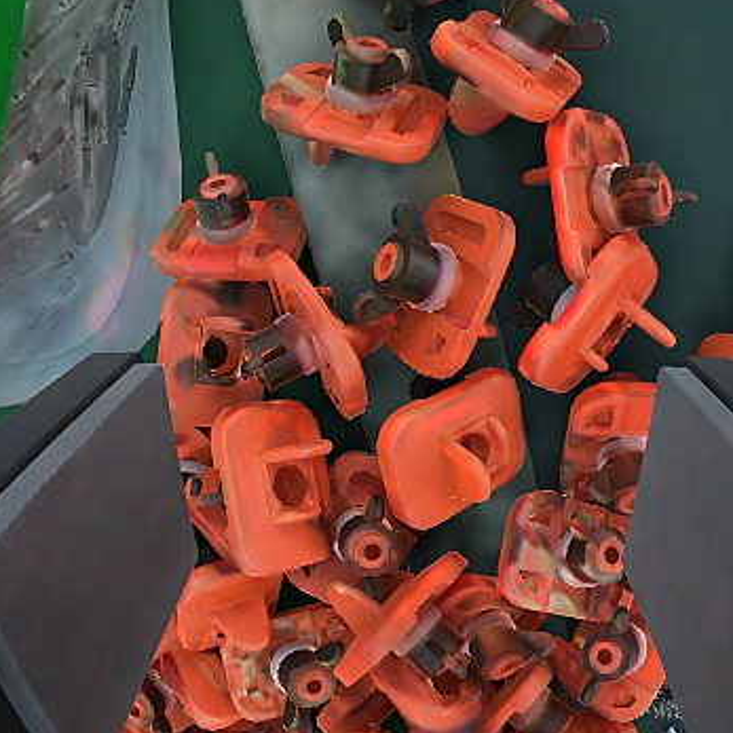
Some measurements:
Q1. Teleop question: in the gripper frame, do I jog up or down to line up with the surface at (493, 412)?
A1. down

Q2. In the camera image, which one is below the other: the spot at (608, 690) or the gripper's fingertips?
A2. The spot at (608, 690)

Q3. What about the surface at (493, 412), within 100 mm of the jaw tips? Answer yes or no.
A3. Yes

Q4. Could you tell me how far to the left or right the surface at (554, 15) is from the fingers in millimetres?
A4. right: 26

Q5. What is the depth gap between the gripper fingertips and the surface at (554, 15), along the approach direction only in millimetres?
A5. 59

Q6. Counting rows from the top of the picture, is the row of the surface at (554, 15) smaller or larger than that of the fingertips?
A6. Smaller

